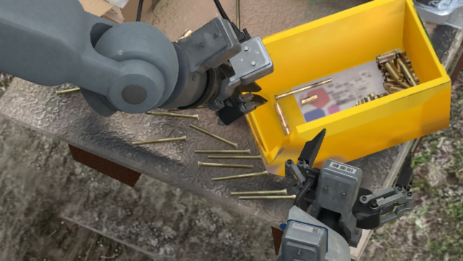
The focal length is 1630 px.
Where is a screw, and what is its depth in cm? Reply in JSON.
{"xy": [172, 140], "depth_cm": 207.5}
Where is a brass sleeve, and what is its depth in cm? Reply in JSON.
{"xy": [389, 66], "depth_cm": 207.5}
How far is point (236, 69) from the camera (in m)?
1.87
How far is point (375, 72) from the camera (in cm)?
209.6
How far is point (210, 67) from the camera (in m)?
1.79
